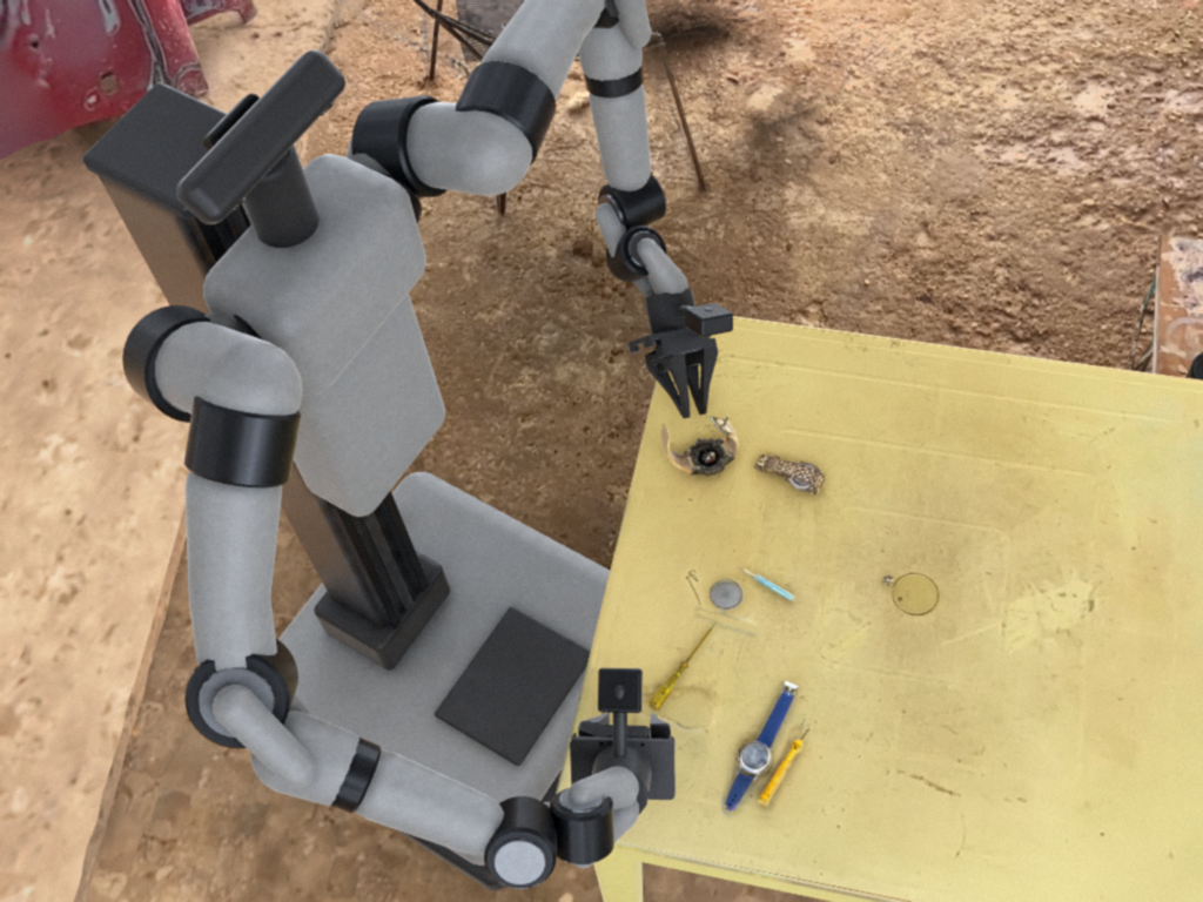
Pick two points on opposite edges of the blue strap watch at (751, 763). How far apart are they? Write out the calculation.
Physical size ≈ 15.4 cm
Endpoints: (728, 809), (792, 682)
Apparent size = sqrt((792 - 728)^2 + (809 - 682)^2) = 142 px
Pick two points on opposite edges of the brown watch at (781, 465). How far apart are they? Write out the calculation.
Physical size ≈ 8.1 cm
Endpoints: (760, 455), (822, 484)
Apparent size = sqrt((822 - 760)^2 + (484 - 455)^2) = 68 px
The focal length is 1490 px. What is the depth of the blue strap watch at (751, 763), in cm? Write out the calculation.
Distance = focal length * physical size / apparent size = 1490 * 15.4 / 142 = 161.6 cm
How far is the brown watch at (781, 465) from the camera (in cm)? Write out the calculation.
Distance = focal length * physical size / apparent size = 1490 * 8.1 / 68 = 177.5 cm
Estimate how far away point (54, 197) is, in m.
2.92
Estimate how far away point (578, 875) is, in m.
2.20
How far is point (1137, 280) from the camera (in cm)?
267.0
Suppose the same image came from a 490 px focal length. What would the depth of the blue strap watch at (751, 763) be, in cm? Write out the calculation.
Distance = focal length * physical size / apparent size = 490 * 15.4 / 142 = 53.1 cm
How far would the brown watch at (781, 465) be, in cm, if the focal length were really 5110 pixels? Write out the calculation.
Distance = focal length * physical size / apparent size = 5110 * 8.1 / 68 = 608.7 cm
